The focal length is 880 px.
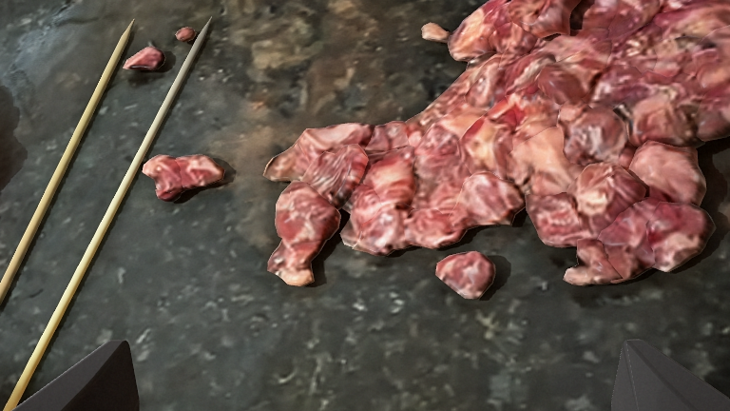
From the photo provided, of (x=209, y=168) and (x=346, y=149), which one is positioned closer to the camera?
(x=346, y=149)

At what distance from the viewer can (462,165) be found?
36.3cm

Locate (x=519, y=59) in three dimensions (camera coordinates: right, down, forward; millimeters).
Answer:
(66, -62, 375)

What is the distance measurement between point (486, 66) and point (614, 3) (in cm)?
6.0

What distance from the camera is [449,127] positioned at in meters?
0.37

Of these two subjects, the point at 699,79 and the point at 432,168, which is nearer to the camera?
the point at 699,79

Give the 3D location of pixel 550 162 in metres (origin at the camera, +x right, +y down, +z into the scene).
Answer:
(0.072, -0.017, 0.340)

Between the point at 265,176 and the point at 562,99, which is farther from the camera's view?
the point at 265,176

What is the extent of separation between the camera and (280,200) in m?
0.36

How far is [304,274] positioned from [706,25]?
0.19 meters

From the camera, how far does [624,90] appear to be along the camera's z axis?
33.9cm

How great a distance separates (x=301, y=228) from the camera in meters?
0.35

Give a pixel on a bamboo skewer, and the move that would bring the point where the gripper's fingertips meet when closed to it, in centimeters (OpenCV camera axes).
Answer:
[79, 129], offset (-14.3, -6.3, 30.0)

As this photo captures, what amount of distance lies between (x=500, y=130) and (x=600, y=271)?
0.07m

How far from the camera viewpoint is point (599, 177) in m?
0.33

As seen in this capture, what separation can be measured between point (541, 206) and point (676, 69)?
2.92 inches

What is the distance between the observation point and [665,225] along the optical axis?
31.5 cm

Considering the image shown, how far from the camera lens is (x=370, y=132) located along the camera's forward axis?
38.4 cm
